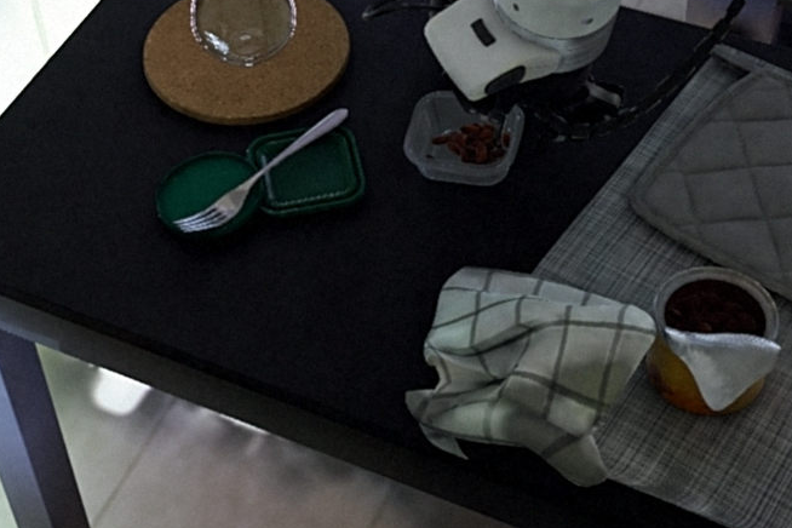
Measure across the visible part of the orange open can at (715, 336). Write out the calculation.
Physical span ≈ 10.5 cm
Edge pixels: (705, 416), (725, 268)
Span in pixels = sqrt((725 - 705)^2 + (416 - 268)^2) = 149 px
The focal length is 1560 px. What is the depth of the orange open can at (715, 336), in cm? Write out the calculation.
Distance from the camera = focal length * physical span / span in pixels = 1560 * 10.5 / 149 = 109.9 cm
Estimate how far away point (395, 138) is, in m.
1.311
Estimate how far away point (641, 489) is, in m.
1.052
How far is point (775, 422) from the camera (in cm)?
109.3
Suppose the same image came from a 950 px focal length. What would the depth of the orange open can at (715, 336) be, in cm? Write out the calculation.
Distance from the camera = focal length * physical span / span in pixels = 950 * 10.5 / 149 = 66.9 cm
